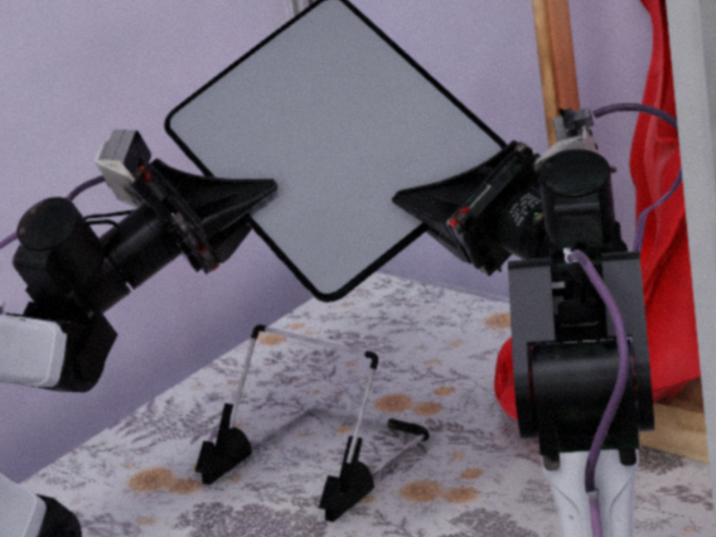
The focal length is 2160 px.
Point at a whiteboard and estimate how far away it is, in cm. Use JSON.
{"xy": [298, 110], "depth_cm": 198.8}
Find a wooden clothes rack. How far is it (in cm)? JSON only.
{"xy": [548, 9], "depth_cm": 214.5}
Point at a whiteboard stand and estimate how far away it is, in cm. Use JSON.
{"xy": [216, 465], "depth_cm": 213.9}
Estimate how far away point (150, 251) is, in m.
1.91
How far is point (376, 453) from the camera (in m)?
2.16
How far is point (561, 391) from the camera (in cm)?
143.5
